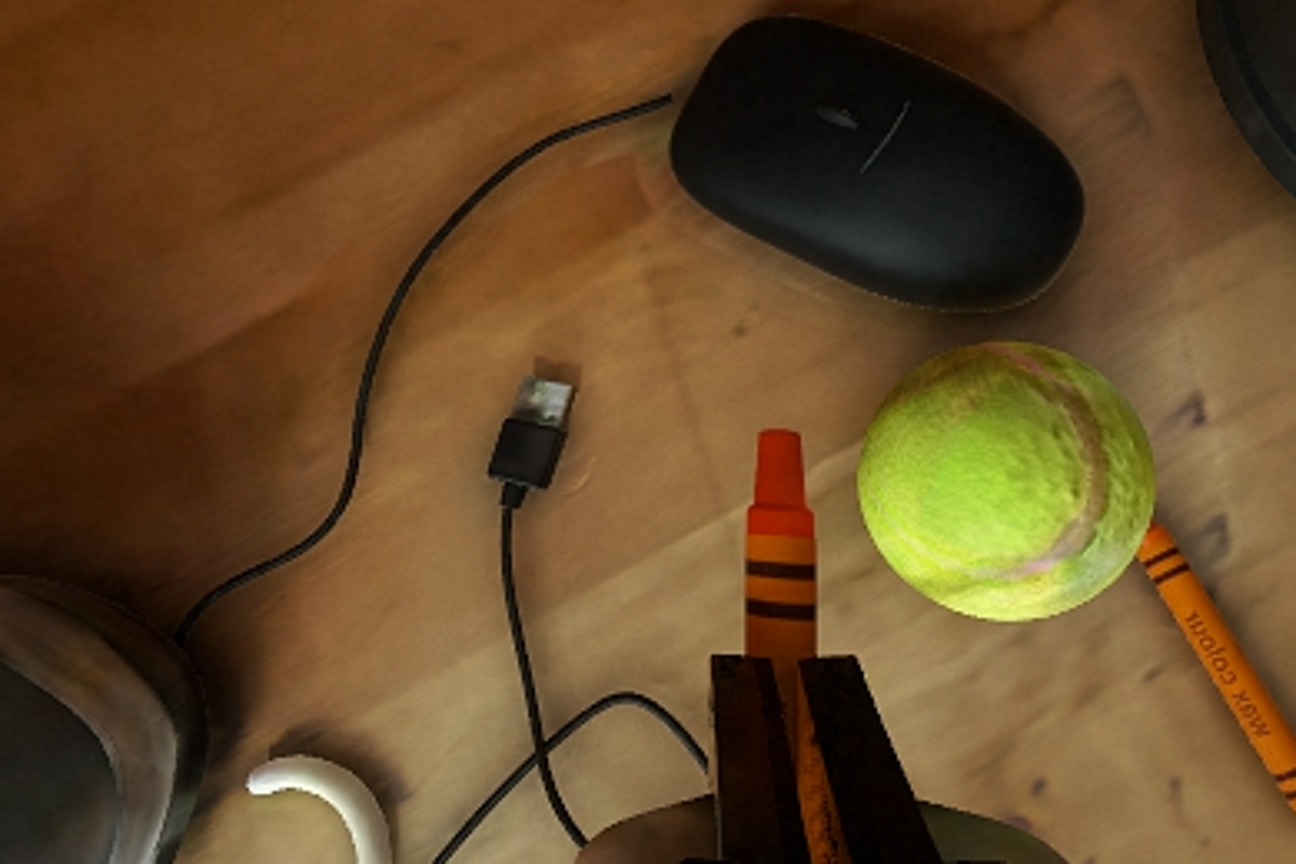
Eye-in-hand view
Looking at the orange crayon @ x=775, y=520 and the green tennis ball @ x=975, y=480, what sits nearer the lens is the orange crayon.
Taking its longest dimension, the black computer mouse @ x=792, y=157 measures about 10.6 cm.
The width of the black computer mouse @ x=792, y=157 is 5.9 cm.
